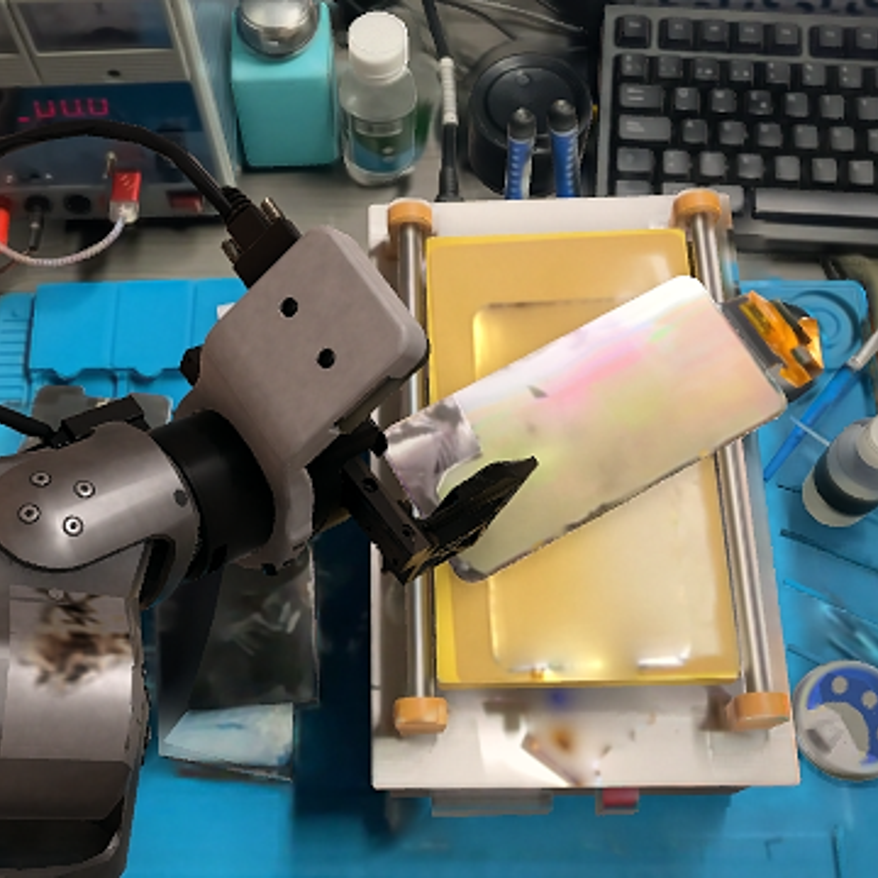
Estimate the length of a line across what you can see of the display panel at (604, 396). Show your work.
Real span ~ 7.4 cm
Edge pixels: (569, 331), (653, 485)
Span in pixels = sqrt((653 - 569)**2 + (485 - 331)**2) = 175 px
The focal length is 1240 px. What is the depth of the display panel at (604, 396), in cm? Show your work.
Distance = focal length * real span / span in pixels = 1240 * 7.4 / 175 = 52.4 cm
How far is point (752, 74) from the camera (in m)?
0.68
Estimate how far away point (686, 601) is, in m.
0.47
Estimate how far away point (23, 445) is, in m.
0.63
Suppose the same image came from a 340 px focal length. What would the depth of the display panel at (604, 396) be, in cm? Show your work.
Distance = focal length * real span / span in pixels = 340 * 7.4 / 175 = 14.4 cm
